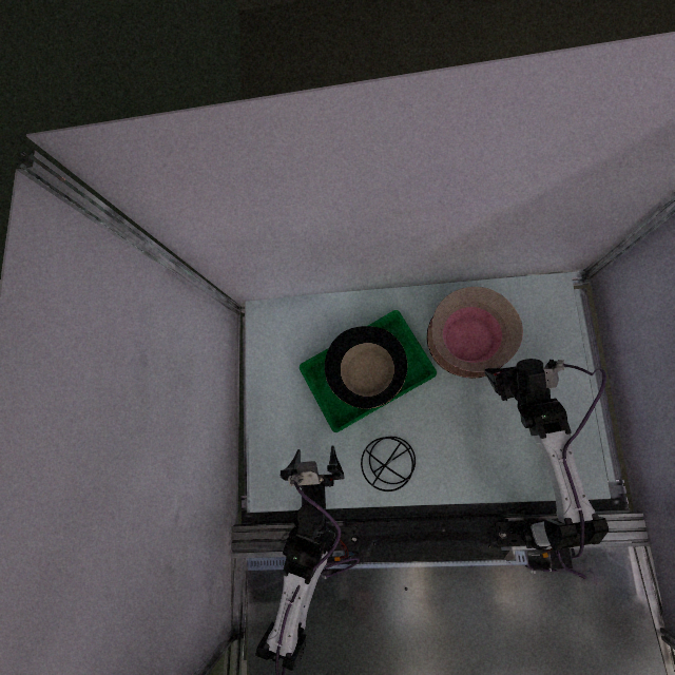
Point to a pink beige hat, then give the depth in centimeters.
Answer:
(484,322), 135.9 centimeters

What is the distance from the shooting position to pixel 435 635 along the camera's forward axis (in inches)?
50.79

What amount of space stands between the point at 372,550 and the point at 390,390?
49.3 centimetres

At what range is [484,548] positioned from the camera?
1.32 meters

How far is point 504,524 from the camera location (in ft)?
4.31

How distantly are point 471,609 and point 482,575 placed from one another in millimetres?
98

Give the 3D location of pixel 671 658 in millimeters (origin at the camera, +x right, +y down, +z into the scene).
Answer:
(899, 865, 1202)

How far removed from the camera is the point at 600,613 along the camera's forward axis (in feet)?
4.08

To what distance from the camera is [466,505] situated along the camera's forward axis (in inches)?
53.72

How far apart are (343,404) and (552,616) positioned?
2.760ft

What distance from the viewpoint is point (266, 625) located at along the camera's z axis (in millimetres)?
1357

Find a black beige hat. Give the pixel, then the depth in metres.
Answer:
[368,353], 1.448 metres

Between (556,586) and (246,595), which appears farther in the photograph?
(246,595)

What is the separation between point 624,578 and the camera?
4.113 feet

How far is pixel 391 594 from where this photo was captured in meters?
1.33

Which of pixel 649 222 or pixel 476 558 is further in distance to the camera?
pixel 476 558

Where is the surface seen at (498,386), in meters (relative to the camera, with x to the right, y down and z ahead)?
(0.406, 0.124, 1.128)

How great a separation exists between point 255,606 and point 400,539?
1.615ft
